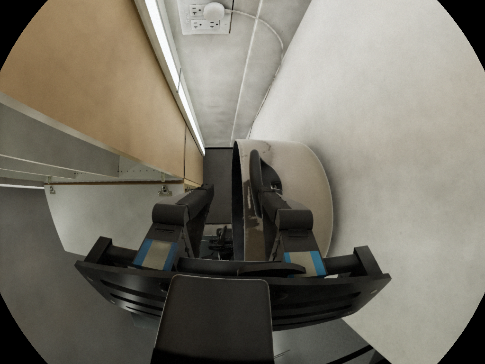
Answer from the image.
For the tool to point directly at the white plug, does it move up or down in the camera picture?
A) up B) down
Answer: A
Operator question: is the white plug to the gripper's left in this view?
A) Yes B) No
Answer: A
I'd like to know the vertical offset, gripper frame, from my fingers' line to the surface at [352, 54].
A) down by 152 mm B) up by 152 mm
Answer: B
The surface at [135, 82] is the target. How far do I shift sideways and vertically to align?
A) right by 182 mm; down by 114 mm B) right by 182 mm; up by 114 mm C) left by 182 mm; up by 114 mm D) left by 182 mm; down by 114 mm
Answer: C
